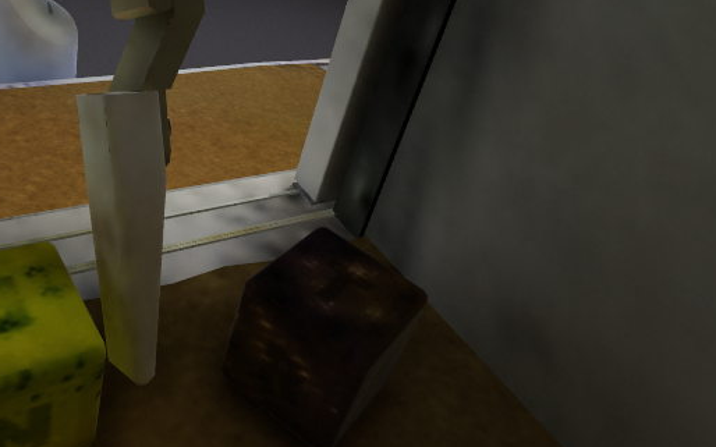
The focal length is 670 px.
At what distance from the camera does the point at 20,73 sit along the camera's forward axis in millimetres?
717

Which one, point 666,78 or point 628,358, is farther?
point 628,358

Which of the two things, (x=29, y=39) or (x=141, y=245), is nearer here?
(x=141, y=245)

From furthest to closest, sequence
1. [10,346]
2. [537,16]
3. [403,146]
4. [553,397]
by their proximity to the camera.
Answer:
[403,146] > [553,397] > [537,16] > [10,346]

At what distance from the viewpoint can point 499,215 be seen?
0.663 feet

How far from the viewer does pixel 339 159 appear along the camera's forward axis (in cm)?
24.9

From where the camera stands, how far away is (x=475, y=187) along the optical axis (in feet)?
0.678

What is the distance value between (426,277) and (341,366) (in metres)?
0.082

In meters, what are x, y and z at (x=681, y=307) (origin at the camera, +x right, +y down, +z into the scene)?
(0.075, 0.019, 0.167)

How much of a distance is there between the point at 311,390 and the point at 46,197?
0.478 meters

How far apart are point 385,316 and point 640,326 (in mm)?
64

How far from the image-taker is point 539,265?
0.195 m

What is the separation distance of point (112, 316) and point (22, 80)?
26.79 inches

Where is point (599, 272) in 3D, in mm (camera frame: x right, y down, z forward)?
(62, 12, 181)

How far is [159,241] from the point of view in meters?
0.148

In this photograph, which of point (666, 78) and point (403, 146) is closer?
point (666, 78)

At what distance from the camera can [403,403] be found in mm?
195

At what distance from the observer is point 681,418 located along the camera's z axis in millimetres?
173

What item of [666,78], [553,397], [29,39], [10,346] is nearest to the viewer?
[10,346]

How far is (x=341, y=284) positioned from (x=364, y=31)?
0.093 meters

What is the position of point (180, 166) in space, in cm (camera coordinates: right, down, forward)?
(-17.8, -5.7, 65.5)

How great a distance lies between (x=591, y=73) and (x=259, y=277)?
97mm

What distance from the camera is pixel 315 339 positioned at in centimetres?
15.5
